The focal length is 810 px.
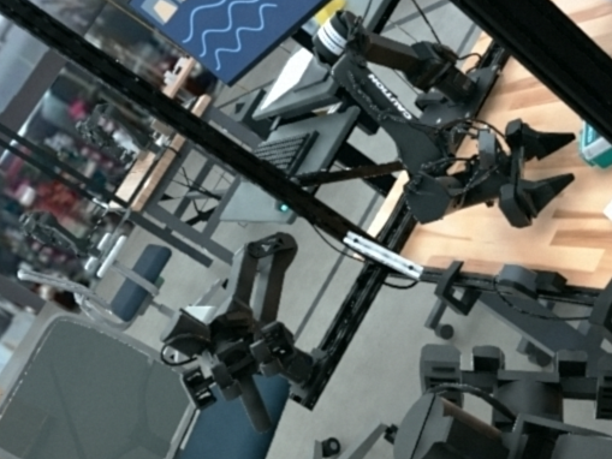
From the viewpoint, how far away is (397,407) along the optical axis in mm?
2796

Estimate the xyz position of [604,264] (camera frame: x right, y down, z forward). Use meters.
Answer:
(0.369, 0.044, 0.989)

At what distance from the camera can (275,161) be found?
7.241 ft

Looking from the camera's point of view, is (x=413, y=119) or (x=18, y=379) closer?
(x=413, y=119)

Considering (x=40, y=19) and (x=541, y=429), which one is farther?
(x=40, y=19)

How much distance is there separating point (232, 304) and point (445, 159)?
463 millimetres

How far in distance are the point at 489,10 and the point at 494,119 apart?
97.4 cm

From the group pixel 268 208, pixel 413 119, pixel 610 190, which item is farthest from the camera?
pixel 268 208

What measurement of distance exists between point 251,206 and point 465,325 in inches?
35.97

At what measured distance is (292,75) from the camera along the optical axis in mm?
2339

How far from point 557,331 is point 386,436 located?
1.09 m

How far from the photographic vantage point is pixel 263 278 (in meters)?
1.53

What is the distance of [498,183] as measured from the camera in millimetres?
1165

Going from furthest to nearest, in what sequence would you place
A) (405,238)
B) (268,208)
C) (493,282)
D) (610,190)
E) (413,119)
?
1. (268,208)
2. (405,238)
3. (413,119)
4. (493,282)
5. (610,190)

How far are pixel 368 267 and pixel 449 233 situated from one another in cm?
20.5

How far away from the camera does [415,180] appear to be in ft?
3.72

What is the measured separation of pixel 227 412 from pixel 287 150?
0.84 meters

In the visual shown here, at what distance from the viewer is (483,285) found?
1.19 meters

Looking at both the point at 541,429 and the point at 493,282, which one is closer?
the point at 541,429

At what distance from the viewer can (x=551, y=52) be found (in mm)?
540

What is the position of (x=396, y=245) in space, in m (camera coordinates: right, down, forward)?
(0.164, 0.030, 1.473)

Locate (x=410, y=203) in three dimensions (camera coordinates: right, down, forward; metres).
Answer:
(0.149, -0.037, 1.151)

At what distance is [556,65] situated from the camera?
0.54 metres
